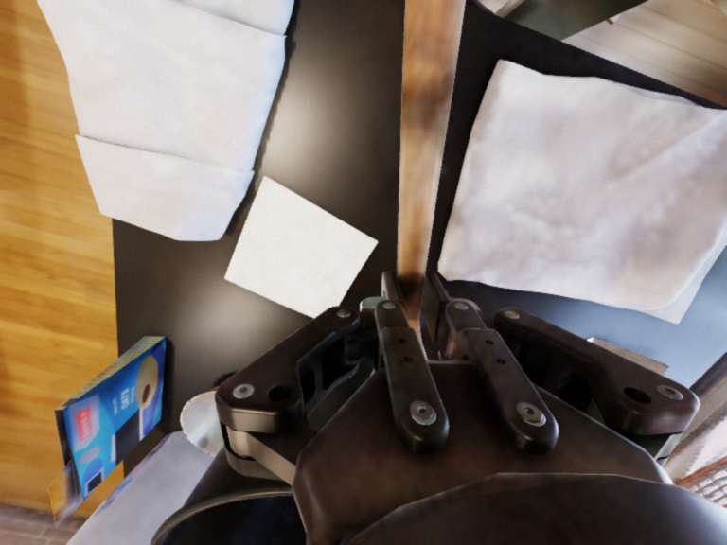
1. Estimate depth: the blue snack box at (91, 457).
Depth: 42.0 centimetres.
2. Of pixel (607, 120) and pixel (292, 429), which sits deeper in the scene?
Pixel (607, 120), by depth.
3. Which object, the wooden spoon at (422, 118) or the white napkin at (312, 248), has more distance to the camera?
The white napkin, by depth.
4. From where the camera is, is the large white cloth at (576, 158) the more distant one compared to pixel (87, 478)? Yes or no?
no
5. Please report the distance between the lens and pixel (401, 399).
I'd estimate 7.5 centimetres.
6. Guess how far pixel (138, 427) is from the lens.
Depth: 50.9 centimetres.
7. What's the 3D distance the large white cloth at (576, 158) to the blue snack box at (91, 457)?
I'd say 73.4 centimetres.
